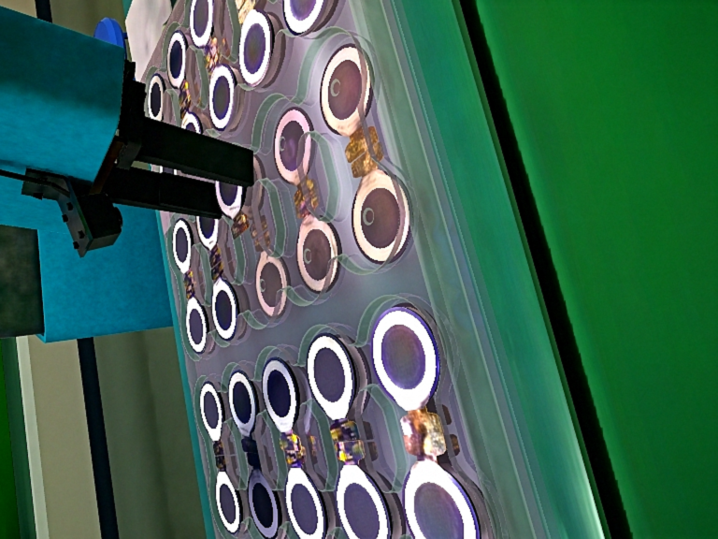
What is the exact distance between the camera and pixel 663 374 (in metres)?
0.181

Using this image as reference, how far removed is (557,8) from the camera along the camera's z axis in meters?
0.203

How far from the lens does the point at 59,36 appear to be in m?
0.233

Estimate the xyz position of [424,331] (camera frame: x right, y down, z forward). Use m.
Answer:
(0.027, 0.026, 0.220)

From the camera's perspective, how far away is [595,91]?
0.634ft

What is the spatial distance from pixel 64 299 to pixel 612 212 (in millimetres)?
520

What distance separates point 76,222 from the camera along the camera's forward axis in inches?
10.93

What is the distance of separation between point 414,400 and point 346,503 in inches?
3.27

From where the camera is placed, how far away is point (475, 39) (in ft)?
0.769

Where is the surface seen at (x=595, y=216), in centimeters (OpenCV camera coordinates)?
(8.7, -1.9, 19.7)

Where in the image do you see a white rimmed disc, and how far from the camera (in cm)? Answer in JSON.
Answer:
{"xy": [227, 207], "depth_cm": 34.6}

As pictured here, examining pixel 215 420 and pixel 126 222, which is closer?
pixel 215 420

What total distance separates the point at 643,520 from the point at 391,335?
0.116 meters

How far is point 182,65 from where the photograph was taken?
1.337ft

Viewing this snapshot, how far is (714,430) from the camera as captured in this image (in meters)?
0.170

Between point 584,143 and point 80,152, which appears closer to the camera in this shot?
point 584,143

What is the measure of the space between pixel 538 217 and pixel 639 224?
3.9 centimetres

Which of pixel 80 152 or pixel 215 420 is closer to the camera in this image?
pixel 80 152
